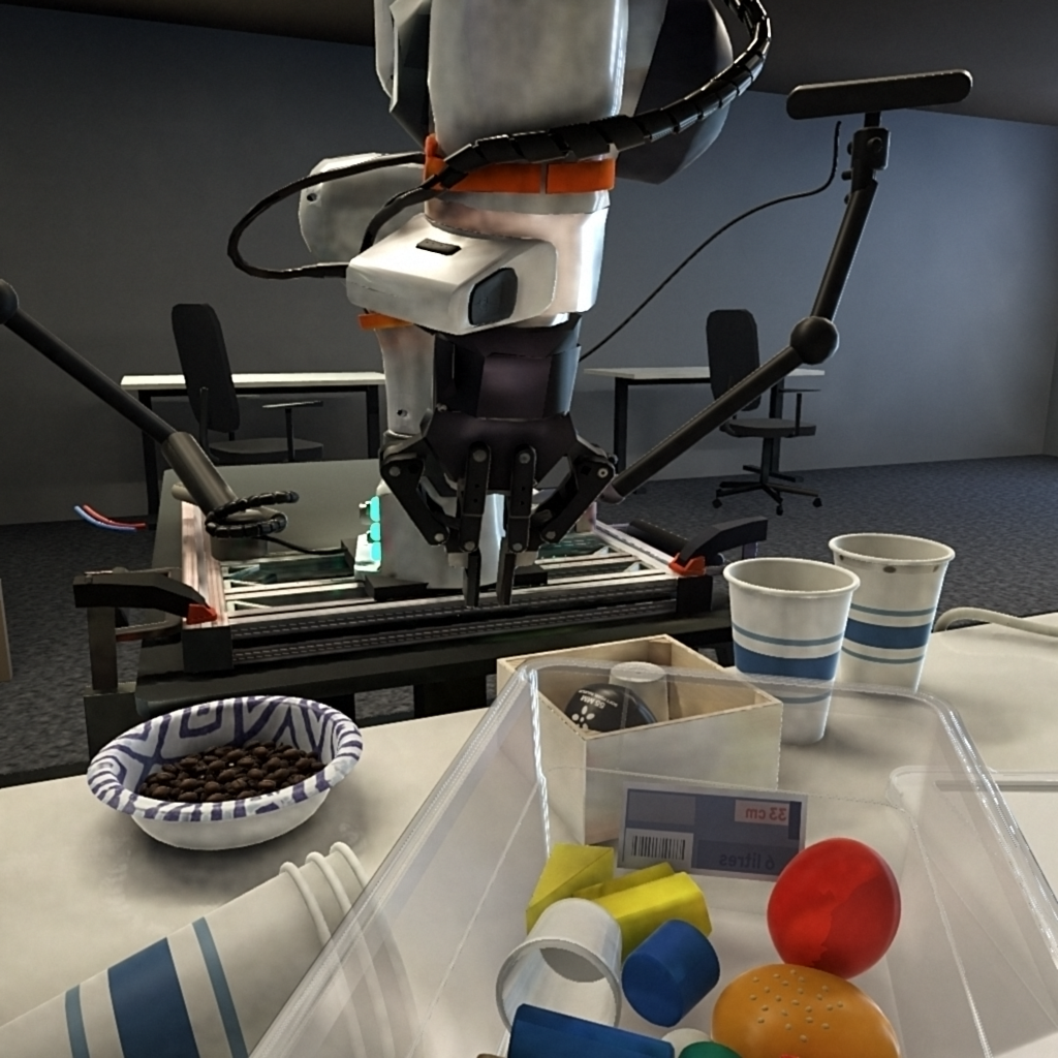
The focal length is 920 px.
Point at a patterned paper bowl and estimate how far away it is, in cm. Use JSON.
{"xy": [324, 732], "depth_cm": 57.8}
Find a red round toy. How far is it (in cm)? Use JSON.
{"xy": [857, 922], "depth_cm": 36.9}
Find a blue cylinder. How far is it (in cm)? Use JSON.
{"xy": [662, 1000], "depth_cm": 36.6}
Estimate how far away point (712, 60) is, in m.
0.468
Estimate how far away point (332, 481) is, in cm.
166.8
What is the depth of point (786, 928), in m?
0.380
